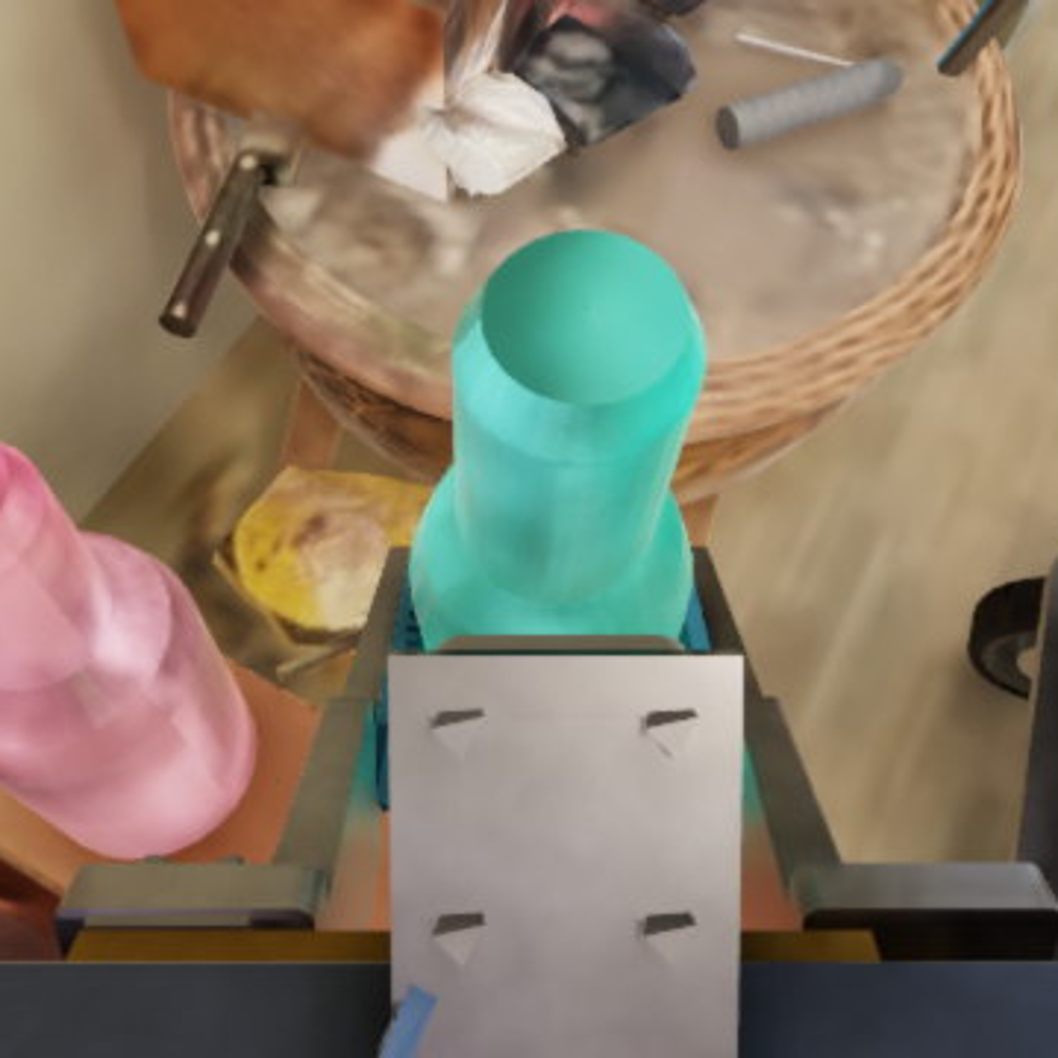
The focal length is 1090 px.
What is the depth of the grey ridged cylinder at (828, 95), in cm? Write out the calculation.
Real size ≈ 11.9 cm
Edges: (717, 131), (901, 72)
Size in pixels = √((901 - 717)² + (131 - 72)²) = 193 px
Distance = focal length · real size / size in pixels = 1090 · 11.9 / 193 = 67.2 cm
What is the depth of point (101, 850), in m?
0.257
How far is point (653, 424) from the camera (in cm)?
11.0
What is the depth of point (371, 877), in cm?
14.6
